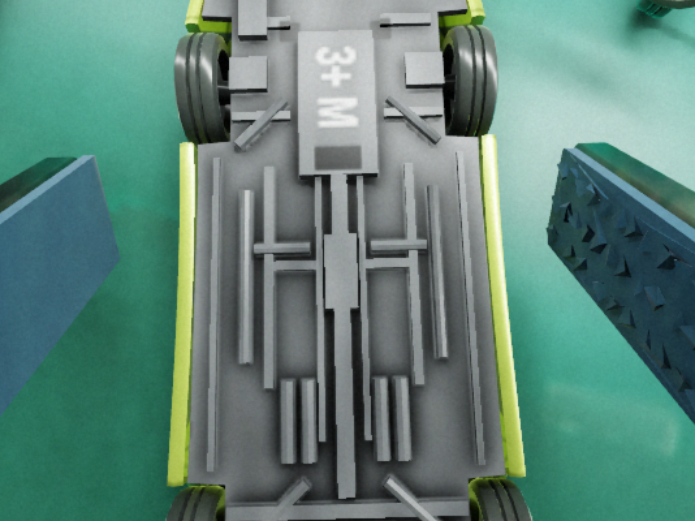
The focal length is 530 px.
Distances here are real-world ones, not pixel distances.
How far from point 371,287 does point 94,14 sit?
0.348ft

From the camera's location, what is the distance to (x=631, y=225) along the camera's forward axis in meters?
0.069

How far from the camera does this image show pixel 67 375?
12.0cm

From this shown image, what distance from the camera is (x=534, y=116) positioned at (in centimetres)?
12.9

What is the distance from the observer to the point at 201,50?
0.089 m

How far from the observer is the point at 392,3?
95 mm

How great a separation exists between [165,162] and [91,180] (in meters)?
0.041

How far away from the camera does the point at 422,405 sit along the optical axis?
0.083 meters

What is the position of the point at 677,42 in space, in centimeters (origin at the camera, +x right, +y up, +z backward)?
(8.2, 5.5, -13.2)

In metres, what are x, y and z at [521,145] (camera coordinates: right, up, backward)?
(0.042, 0.028, -0.128)

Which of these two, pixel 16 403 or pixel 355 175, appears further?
pixel 16 403

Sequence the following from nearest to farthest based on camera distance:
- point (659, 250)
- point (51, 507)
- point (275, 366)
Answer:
point (659, 250), point (275, 366), point (51, 507)

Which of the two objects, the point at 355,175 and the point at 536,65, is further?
the point at 536,65

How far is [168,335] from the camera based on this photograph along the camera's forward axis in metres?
0.122

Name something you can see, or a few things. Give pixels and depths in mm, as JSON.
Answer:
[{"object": "green toy car", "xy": [365, 249], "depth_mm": 86}]

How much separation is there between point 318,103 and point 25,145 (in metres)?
0.083

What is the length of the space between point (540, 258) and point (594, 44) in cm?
5.6

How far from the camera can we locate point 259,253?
3.38 inches
